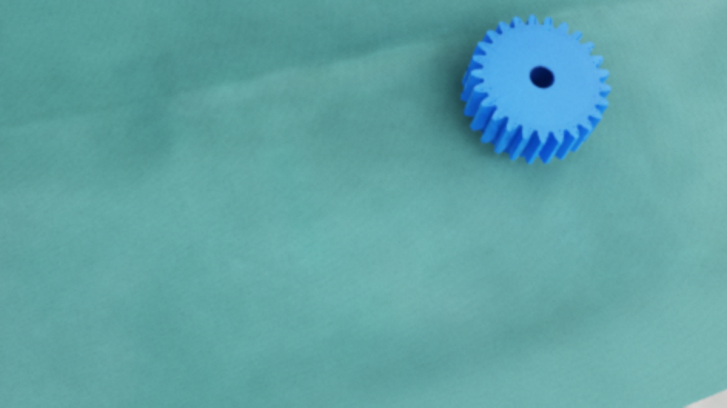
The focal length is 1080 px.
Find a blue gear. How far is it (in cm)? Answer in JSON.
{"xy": [556, 97], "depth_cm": 60.1}
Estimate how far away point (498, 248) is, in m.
0.604
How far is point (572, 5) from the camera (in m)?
0.686
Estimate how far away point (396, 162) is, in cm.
61.3
